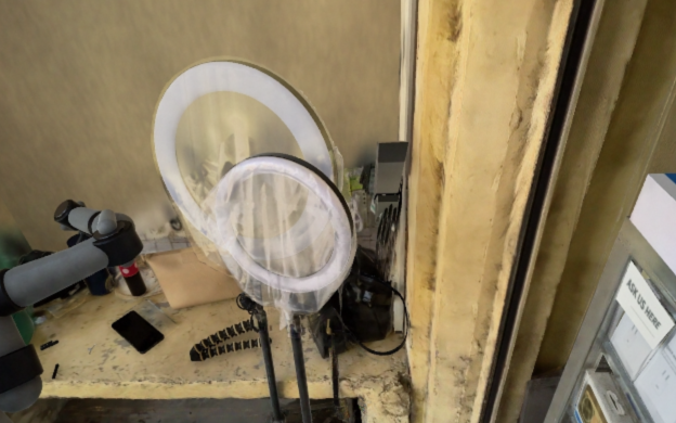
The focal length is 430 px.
The black flexible tripod seen at x=198, y=353 and pixel x=163, y=250: which of them is farther from the lens? -> Pixel x=163, y=250
Estimate the distance between the camera and pixel x=347, y=304. -> Around 1.14 meters
How do the ring light seen at x=290, y=247 and pixel x=33, y=332 compare, which is closer to the camera? -> The ring light seen at x=290, y=247
Could you check if pixel x=231, y=335 is closer to the camera than 3.1 meters? Write 1 for yes and 0 for no. -> 1
